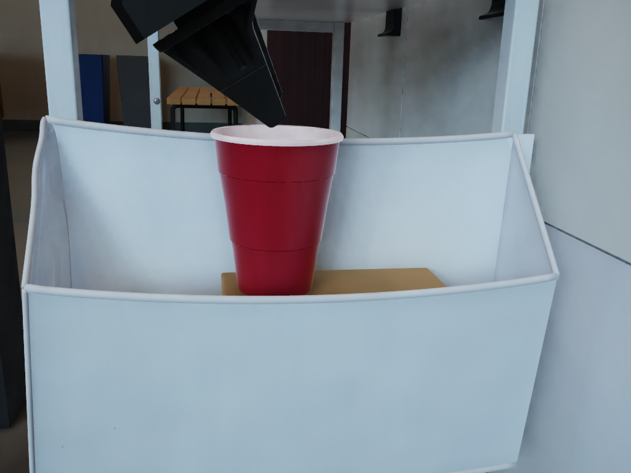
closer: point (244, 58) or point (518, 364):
point (244, 58)
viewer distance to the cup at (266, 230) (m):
0.414
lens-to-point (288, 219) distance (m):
0.413
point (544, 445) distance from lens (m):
0.532
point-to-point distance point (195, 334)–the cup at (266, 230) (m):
0.084
